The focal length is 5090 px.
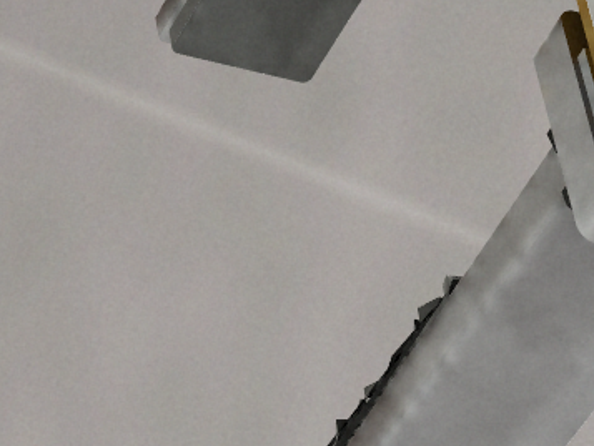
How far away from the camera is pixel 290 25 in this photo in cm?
62.0

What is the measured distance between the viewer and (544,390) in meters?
0.54

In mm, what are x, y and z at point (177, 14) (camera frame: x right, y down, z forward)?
(-15, -25, 620)

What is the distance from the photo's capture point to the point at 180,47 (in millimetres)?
620

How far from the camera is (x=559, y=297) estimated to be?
53.0 centimetres

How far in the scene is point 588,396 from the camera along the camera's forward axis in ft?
1.78

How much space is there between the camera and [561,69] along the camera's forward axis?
0.51m

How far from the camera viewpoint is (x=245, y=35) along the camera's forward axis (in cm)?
62.0

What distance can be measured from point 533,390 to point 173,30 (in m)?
0.10

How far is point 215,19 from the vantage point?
2.025ft

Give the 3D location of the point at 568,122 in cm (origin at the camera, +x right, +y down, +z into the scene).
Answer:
(2.7, -1.0, 50.1)

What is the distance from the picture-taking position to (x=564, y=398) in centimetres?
54.3

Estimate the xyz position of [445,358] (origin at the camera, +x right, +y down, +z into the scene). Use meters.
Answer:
(0.016, 0.014, 0.535)
